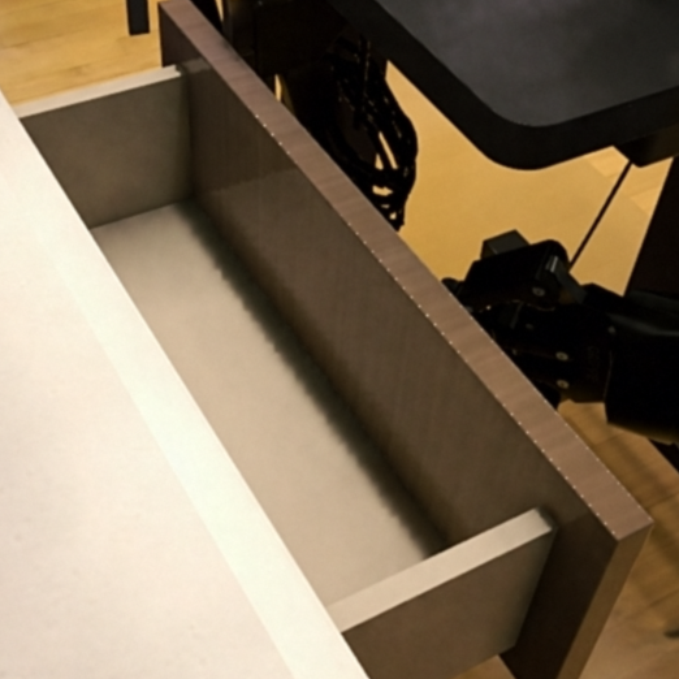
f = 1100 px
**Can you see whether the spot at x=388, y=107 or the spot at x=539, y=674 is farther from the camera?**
The spot at x=388, y=107.

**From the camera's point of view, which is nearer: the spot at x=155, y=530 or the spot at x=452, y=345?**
The spot at x=155, y=530.

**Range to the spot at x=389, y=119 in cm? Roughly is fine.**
70 centimetres.

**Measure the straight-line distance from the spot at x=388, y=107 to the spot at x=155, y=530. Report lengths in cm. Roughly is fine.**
43 centimetres.

